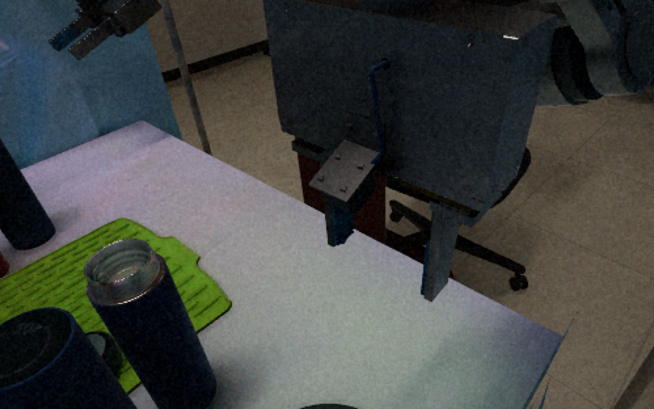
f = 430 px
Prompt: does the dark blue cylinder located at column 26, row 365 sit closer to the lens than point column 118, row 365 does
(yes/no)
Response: Yes.

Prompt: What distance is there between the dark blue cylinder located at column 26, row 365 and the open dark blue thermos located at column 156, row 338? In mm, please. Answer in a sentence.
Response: I'd say 113 mm.

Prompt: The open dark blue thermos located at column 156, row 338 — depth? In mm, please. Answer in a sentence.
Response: The depth is 380 mm.

